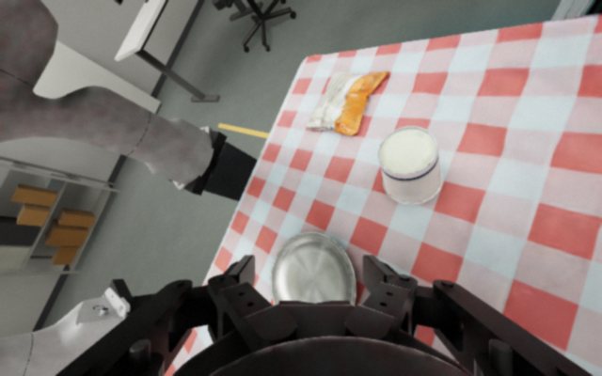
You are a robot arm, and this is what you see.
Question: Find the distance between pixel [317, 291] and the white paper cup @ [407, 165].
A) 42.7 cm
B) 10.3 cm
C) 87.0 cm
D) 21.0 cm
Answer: D

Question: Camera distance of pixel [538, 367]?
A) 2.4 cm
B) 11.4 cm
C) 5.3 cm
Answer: C

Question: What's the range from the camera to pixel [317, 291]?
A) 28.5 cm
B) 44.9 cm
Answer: A

